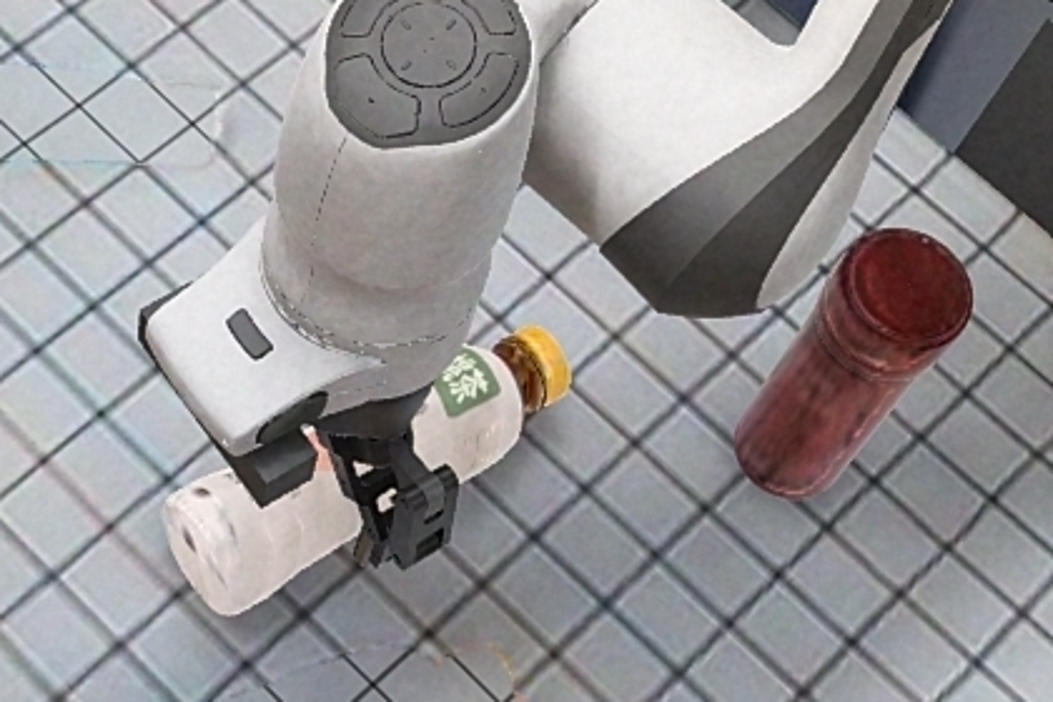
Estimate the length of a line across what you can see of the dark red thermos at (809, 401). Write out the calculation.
Physical size: about 5.6 cm
Endpoints: (769, 374), (867, 441)
Size in pixels = sqrt((867 - 769)^2 + (441 - 374)^2) = 119 px
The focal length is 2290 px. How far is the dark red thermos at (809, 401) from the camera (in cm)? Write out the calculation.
Distance from the camera = focal length * physical size / size in pixels = 2290 * 5.6 / 119 = 107.8 cm
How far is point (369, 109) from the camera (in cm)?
75.9
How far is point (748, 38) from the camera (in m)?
0.818
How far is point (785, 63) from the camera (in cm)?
79.6
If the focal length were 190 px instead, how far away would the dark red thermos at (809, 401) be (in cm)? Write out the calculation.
Distance from the camera = focal length * physical size / size in pixels = 190 * 5.6 / 119 = 8.9 cm
